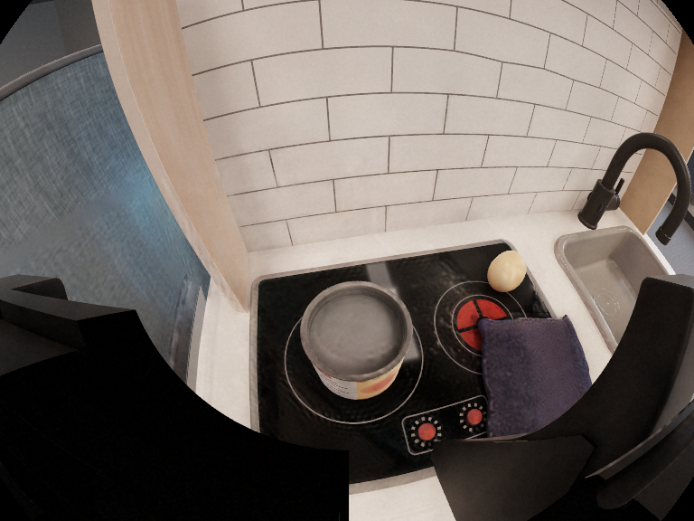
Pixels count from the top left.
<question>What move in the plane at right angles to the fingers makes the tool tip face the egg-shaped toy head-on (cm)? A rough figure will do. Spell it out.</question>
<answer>Fourteen centimetres to the right, six centimetres up.</answer>
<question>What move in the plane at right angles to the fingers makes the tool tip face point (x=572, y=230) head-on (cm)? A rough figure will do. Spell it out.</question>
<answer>Twenty-nine centimetres to the right, ten centimetres up.</answer>
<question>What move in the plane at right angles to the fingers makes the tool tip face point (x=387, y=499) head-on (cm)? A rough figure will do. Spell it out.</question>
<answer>Two centimetres to the right, seven centimetres down.</answer>
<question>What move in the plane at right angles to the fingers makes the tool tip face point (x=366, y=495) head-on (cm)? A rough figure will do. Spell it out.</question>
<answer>One centimetre to the right, seven centimetres down.</answer>
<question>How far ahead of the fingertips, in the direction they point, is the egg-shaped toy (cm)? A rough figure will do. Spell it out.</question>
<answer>Eleven centimetres.</answer>
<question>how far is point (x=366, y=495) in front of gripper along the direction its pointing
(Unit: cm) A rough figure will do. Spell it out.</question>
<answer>Two centimetres.</answer>
